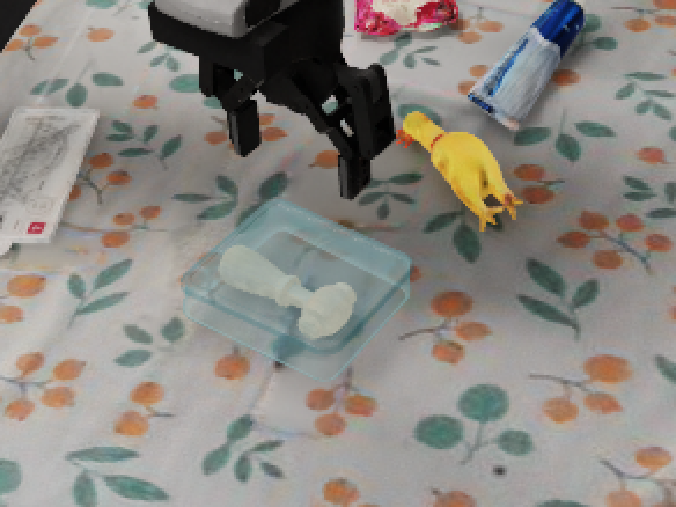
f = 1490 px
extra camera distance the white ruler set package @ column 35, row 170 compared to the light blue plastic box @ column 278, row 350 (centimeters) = 18.9
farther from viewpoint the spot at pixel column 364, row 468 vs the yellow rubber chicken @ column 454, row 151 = yellow rubber chicken @ column 454, row 151
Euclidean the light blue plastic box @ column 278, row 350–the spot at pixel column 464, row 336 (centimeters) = 13.3
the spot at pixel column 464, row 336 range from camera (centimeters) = 106.6
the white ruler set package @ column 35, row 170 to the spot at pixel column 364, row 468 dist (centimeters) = 42.8
